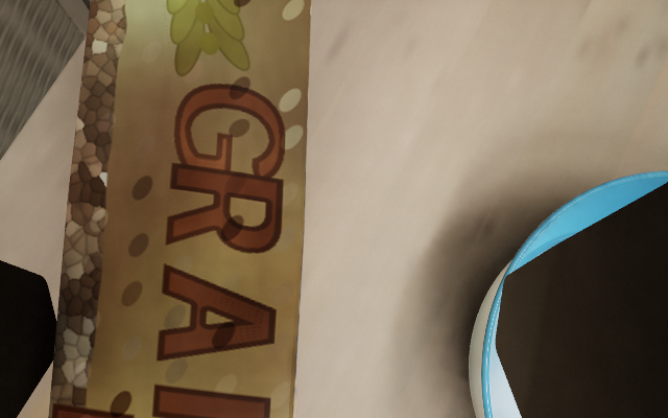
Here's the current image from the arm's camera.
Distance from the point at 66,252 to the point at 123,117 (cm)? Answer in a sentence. The real-world distance between the point at 123,117 and the point at 66,252 is approximately 2.0 cm.
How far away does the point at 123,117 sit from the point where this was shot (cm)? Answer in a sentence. The z-distance from the camera to the point at 123,117 is 8.2 cm.
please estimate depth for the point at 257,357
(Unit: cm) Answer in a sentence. The depth of the point at 257,357 is 7.7 cm.
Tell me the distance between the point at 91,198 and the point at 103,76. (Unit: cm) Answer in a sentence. The distance separating the point at 91,198 and the point at 103,76 is roughly 1.7 cm.
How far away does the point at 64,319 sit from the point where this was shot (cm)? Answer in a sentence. The estimated depth of the point at 64,319 from the camera is 7.7 cm.
